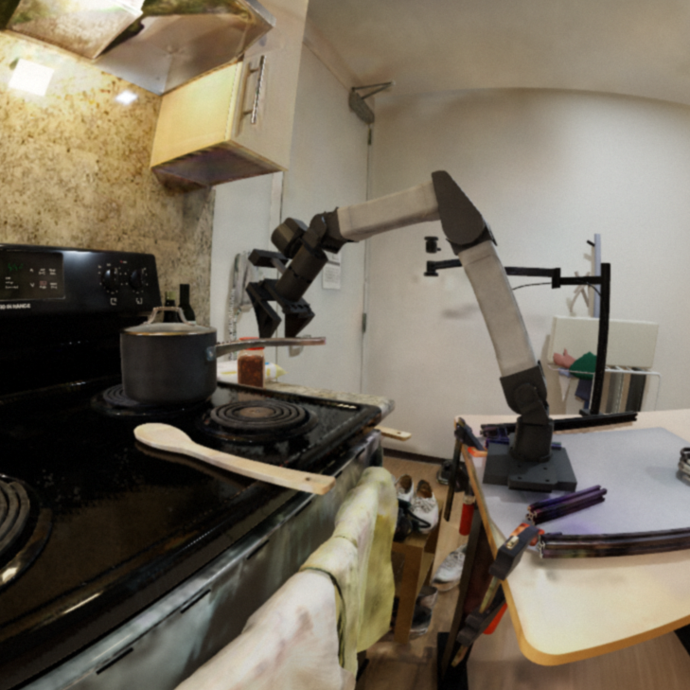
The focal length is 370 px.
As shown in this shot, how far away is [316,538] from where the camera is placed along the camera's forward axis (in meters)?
0.406

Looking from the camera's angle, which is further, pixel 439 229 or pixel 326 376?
pixel 439 229

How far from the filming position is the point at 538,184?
189.3 centimetres

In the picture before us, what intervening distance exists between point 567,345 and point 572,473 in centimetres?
158.0

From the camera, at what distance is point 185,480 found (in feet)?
1.108

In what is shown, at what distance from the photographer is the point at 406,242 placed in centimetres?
228.7

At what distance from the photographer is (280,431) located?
1.927 ft

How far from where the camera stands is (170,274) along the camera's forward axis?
95.3cm

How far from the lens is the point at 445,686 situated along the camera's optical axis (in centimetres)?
67.8

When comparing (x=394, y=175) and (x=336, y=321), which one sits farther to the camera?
(x=394, y=175)

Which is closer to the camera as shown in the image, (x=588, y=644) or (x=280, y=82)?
(x=588, y=644)

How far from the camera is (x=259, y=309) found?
2.323ft

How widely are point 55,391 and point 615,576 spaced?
90.4 cm

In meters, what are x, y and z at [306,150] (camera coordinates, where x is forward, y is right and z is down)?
(1.526, -0.184, -0.884)

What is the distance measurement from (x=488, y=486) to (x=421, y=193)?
1.489ft

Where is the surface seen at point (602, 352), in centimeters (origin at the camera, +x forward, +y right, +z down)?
(71.5, 59.6, 2.1)

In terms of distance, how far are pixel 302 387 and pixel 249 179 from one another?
0.795 meters
